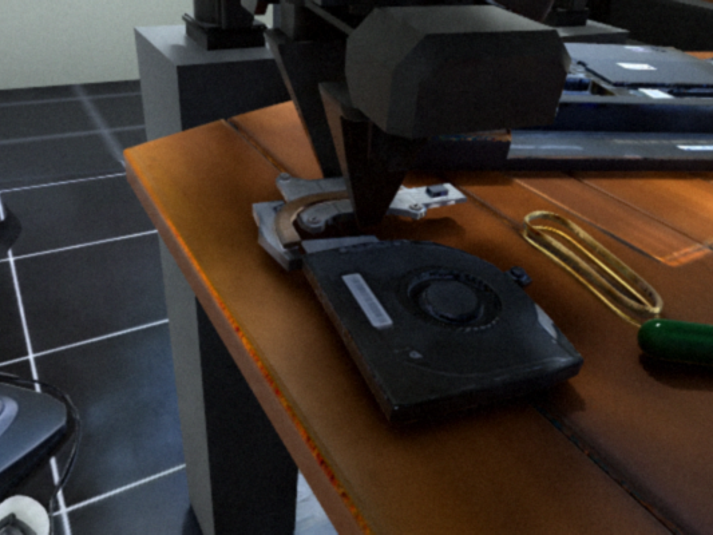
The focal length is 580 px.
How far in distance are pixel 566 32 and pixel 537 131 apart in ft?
1.39

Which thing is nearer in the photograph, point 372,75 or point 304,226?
point 372,75

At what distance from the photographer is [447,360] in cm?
19.2

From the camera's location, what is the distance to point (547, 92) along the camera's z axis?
0.18 meters

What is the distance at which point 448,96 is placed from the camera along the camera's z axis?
0.541 ft

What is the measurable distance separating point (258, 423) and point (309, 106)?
0.61 m

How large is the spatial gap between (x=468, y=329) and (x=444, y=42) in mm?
97

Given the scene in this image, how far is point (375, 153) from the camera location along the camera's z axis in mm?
235

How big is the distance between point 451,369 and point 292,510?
2.840 feet

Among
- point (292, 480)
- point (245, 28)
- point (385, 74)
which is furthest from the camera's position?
point (292, 480)

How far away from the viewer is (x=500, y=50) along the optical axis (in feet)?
0.54

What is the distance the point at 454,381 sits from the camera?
0.18m

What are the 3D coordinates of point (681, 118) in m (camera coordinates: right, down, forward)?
(0.220, -0.101, 0.401)

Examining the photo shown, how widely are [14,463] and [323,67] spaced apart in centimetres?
103.7

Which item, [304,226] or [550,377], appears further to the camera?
[304,226]

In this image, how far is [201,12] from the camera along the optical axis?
529mm

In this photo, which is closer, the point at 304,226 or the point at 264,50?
the point at 304,226

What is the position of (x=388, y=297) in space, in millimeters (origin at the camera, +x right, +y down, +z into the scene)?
(12, 11, 216)

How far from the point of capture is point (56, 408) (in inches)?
44.10

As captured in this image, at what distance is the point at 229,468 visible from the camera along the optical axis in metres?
0.81

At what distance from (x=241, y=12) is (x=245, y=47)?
0.109ft

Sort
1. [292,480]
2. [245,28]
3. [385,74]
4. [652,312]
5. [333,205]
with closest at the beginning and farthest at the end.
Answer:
[385,74], [652,312], [333,205], [245,28], [292,480]

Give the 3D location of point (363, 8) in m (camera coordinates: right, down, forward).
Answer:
(0.002, -0.094, 0.210)
